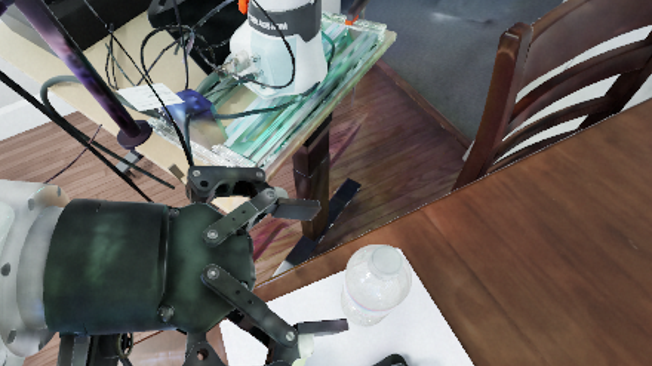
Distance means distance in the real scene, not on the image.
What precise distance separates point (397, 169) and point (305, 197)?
0.747 metres

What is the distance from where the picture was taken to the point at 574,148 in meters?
0.573

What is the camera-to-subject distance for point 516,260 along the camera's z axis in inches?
17.86

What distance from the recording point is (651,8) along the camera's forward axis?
0.572 metres

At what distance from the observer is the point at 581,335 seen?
0.397m

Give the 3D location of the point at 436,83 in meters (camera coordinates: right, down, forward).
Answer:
(0.606, -0.562, 1.845)

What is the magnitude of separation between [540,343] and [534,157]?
0.313 metres

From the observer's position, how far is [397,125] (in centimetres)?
167.0

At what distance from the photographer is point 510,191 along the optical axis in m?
0.522

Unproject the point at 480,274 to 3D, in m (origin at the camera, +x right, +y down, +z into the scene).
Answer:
(0.217, 0.140, 0.439)

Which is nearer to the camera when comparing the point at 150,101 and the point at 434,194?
the point at 150,101

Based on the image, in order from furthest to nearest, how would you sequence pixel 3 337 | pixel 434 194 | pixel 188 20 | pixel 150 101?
pixel 434 194
pixel 188 20
pixel 150 101
pixel 3 337

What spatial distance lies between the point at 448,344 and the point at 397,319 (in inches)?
2.62

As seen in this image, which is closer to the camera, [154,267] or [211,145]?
[154,267]

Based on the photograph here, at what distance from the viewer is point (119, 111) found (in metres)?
0.512

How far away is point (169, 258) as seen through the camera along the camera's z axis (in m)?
0.146

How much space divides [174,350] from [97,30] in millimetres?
910
